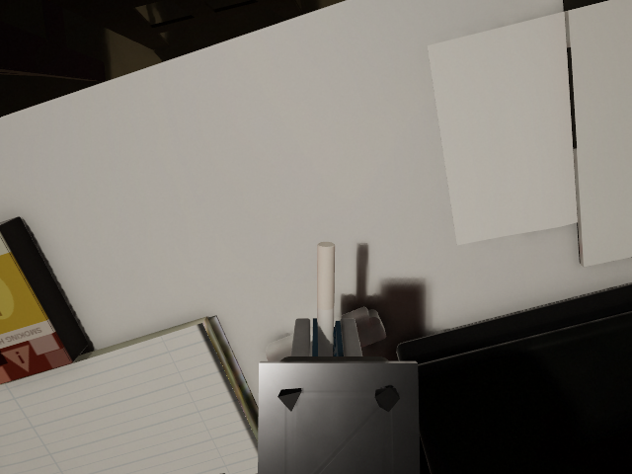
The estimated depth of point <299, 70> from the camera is 10 in.
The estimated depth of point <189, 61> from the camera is 10 in.
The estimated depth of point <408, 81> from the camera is 10 in.
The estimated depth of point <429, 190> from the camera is 11 in.
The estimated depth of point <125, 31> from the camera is 30 in.
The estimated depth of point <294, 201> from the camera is 11 in.
